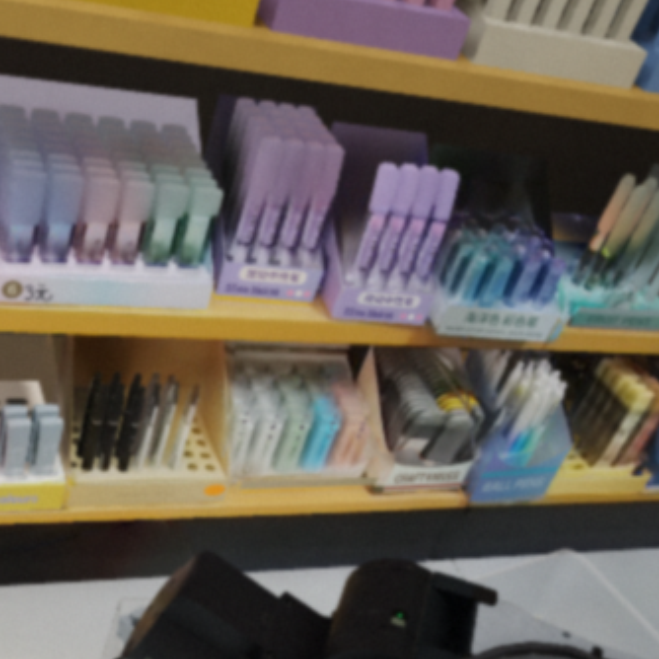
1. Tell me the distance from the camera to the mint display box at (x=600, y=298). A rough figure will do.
approx. 107 centimeters
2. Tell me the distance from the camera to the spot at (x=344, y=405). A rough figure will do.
approx. 109 centimeters
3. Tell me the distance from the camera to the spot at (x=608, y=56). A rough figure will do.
approx. 93 centimeters
